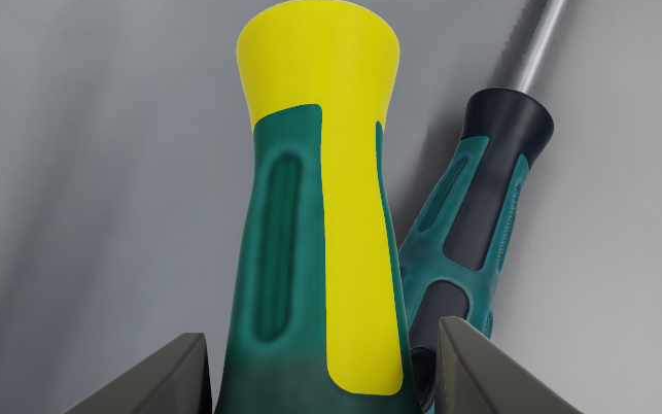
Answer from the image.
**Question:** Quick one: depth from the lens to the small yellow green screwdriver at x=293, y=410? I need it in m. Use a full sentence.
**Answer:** The estimated depth of the small yellow green screwdriver at x=293, y=410 from the camera is 0.083 m.

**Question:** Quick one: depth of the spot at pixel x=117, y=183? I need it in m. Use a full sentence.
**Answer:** The estimated depth of the spot at pixel x=117, y=183 from the camera is 0.209 m.

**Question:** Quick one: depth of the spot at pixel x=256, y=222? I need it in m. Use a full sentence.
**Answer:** The estimated depth of the spot at pixel x=256, y=222 from the camera is 0.098 m.

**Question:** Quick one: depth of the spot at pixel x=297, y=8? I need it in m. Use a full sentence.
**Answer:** The estimated depth of the spot at pixel x=297, y=8 from the camera is 0.104 m.

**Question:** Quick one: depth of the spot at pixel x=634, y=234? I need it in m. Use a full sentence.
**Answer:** The estimated depth of the spot at pixel x=634, y=234 from the camera is 0.224 m.

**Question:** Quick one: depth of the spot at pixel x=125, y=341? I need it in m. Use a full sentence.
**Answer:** The estimated depth of the spot at pixel x=125, y=341 from the camera is 0.197 m.

